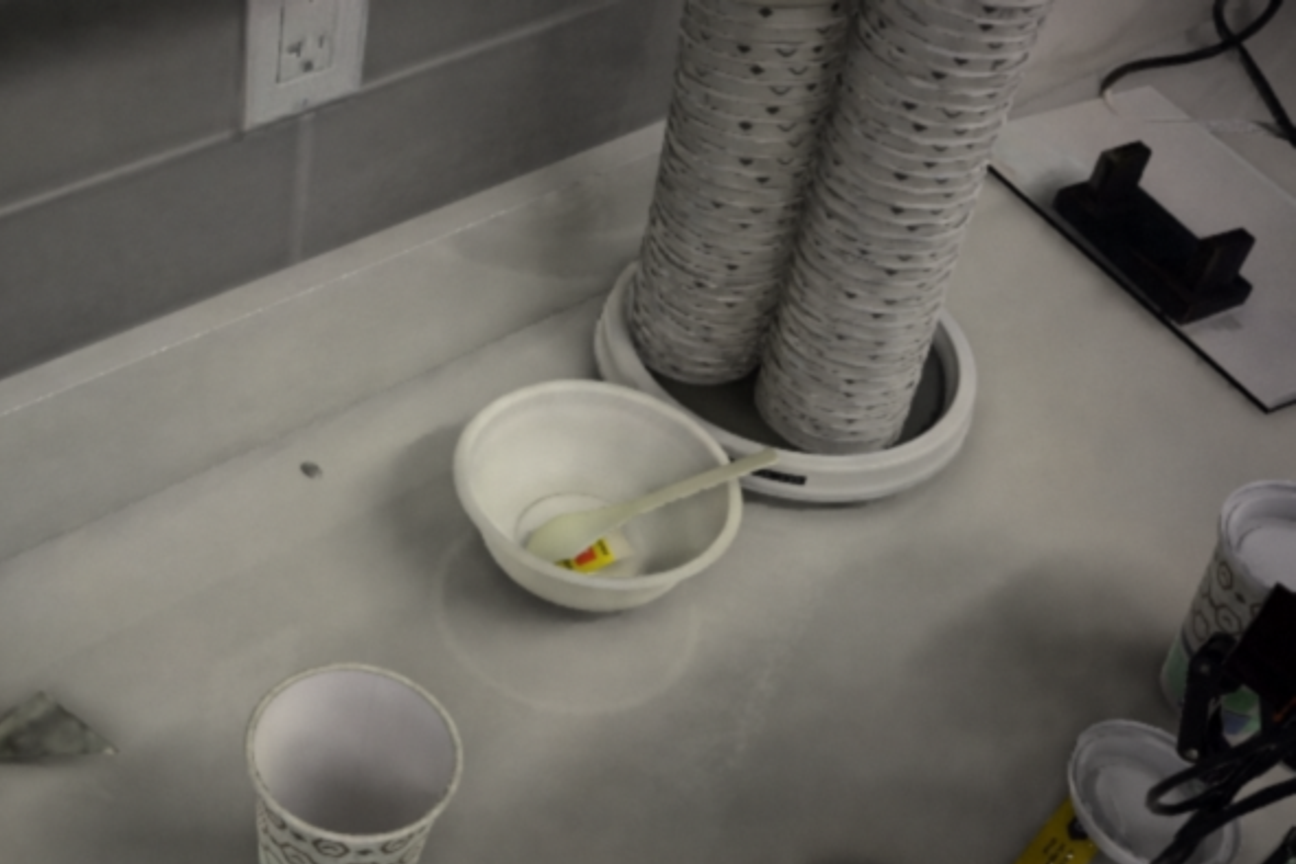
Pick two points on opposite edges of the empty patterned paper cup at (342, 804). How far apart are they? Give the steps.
Physical size ≈ 7.9 cm
Edges: (256, 804), (448, 804)
Size in the image = 448 - 256 = 192 px
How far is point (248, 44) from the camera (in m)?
0.87
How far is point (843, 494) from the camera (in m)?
1.06
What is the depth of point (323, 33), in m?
0.89
